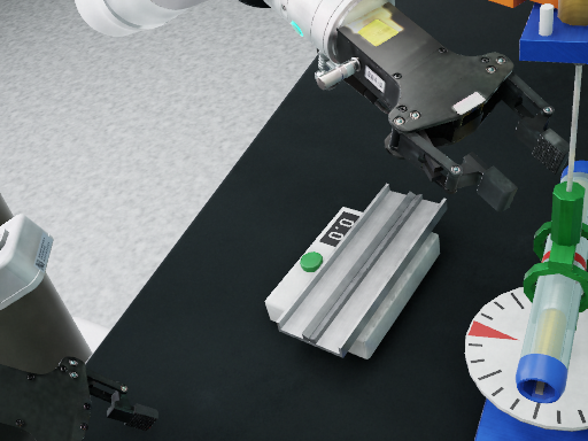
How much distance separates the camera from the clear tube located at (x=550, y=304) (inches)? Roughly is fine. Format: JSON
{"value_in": 15}
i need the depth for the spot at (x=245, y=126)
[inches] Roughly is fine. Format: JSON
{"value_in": 87}
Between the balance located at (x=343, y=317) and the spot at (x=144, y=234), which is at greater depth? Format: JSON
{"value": "spot at (x=144, y=234)"}
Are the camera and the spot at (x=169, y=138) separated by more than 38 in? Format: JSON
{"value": true}
